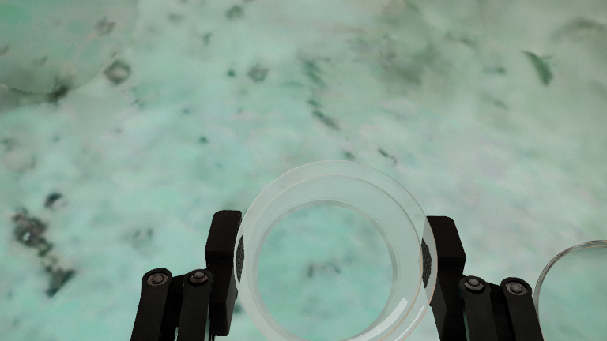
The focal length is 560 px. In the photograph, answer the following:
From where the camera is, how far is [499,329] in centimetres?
12.9

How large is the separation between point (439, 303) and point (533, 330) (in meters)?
0.024

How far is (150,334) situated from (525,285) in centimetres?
9.1

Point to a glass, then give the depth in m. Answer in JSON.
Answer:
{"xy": [333, 271], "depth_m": 0.139}

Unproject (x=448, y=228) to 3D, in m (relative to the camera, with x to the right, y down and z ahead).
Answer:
(0.041, 0.016, 0.157)

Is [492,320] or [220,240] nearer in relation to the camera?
[492,320]

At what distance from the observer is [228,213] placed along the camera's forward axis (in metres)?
0.161

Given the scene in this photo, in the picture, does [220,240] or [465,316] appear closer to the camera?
[465,316]

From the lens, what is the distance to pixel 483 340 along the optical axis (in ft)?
0.405

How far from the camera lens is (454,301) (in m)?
0.137

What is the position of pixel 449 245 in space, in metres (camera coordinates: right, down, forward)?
(0.039, 0.020, 0.151)

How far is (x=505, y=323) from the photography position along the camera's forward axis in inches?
5.15

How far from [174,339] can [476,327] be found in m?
0.075

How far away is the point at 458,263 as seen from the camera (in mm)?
148

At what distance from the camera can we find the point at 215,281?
14.2cm

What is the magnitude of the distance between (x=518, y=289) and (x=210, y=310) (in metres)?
0.076

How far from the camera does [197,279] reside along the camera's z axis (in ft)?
0.458
